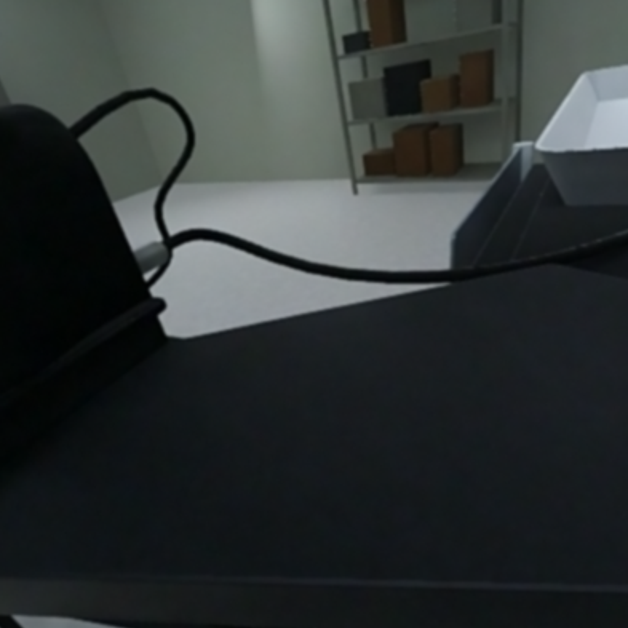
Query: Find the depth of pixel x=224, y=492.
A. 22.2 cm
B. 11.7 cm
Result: B
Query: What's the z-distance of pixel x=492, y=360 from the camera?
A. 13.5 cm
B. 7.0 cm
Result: A
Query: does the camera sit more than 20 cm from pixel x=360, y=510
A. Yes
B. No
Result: B
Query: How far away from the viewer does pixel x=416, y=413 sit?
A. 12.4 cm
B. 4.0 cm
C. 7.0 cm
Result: A
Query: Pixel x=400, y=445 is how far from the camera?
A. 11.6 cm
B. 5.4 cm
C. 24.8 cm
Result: A
